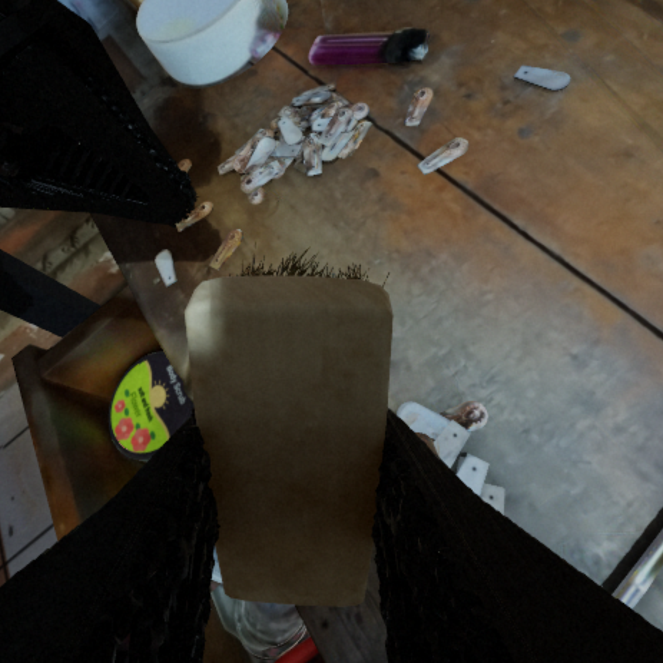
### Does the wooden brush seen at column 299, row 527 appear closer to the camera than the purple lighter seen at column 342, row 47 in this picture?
yes

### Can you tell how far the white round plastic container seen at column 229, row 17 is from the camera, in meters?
0.315

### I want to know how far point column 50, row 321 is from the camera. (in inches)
22.0

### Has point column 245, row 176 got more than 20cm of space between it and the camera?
yes

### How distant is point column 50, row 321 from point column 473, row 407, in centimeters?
51.6

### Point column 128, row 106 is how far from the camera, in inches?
7.2

